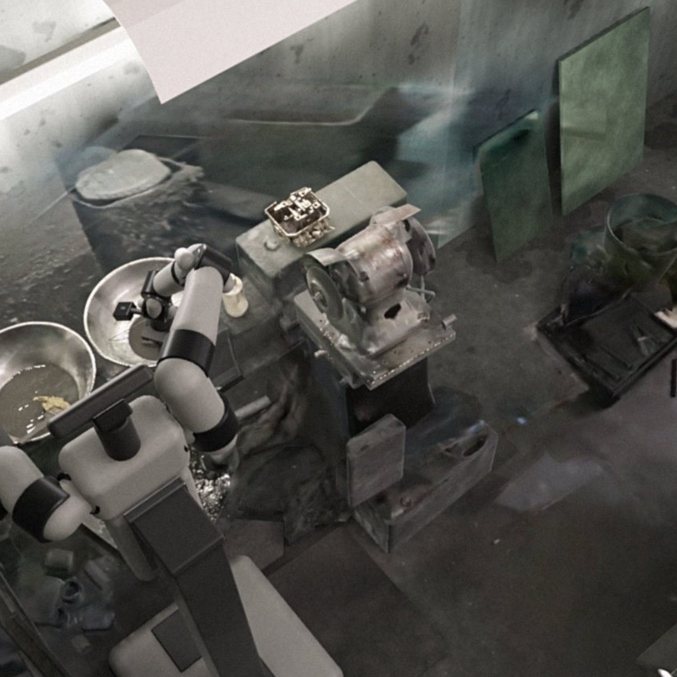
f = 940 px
i need the depth for the grinding wheel machine @ (357,266) Around 196 centimetres.
Can you tell how far the grinder wheel @ (328,294) is from the camera? Around 197 centimetres.
At what distance from the camera does the spot at pixel (93,128) appear? Around 210 centimetres.
Find the depth of the spot at pixel (168,94). Around 182 centimetres.
